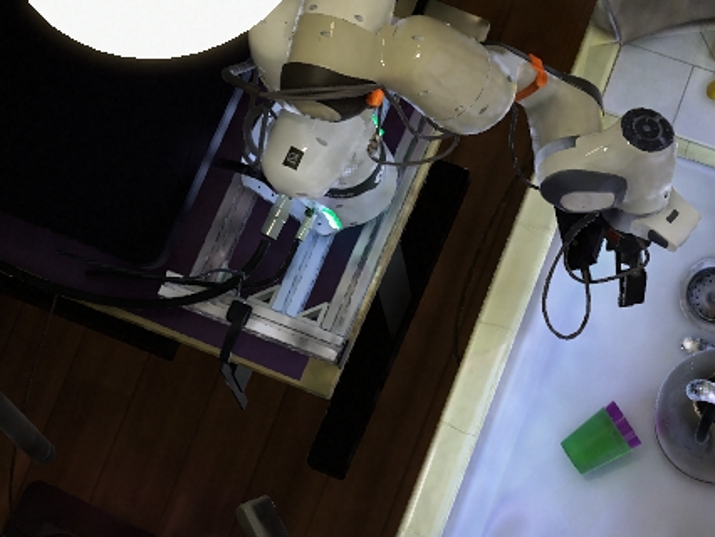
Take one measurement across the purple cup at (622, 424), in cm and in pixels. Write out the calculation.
True size ≈ 7.2 cm
Endpoints: (609, 404), (636, 446)
Size in the image = √((636 - 609)² + (446 - 404)²) = 50 px
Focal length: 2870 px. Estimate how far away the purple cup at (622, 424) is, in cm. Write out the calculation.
Distance = focal length · true size / size in the image = 2870 · 7.2 / 50 = 413.3 cm
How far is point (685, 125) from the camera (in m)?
4.159
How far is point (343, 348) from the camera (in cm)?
405.9
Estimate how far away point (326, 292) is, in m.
4.115
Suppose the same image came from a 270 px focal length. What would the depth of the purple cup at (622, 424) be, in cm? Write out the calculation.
Distance = focal length · true size / size in the image = 270 · 7.2 / 50 = 38.9 cm
